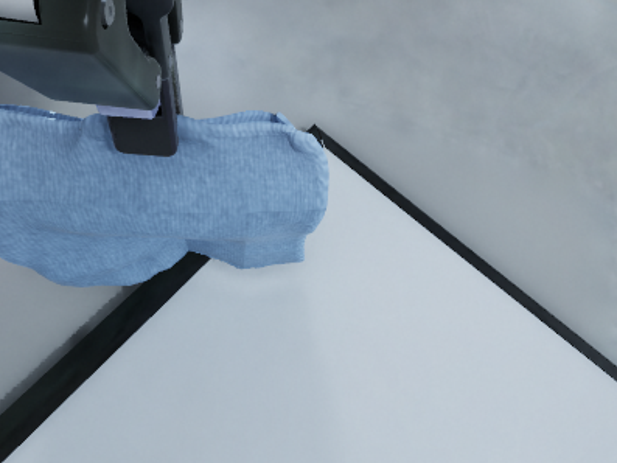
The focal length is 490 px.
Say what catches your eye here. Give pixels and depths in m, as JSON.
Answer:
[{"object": "blue towel", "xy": [8, 160], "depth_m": 0.219}]

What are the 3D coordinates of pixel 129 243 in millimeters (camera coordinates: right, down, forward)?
(-93, 5, 282)

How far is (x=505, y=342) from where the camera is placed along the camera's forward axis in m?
0.348

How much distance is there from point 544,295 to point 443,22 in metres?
0.290

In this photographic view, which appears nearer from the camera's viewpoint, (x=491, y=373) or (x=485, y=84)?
(x=491, y=373)

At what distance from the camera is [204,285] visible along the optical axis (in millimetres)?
342

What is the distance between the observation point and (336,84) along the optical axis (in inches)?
16.94

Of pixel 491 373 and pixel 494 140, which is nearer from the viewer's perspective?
pixel 491 373

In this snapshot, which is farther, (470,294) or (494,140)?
(494,140)

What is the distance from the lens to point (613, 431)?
33.3cm

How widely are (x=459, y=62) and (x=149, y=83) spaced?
1.303 feet

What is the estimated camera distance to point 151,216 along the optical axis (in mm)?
225

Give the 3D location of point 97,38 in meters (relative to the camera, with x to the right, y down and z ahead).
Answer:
(-0.038, -0.036, 0.094)

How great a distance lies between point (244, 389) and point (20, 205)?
0.166 m

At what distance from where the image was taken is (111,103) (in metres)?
0.139

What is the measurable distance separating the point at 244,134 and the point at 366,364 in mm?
192

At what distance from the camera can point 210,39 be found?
16.96 inches

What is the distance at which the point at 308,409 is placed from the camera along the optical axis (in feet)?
1.053
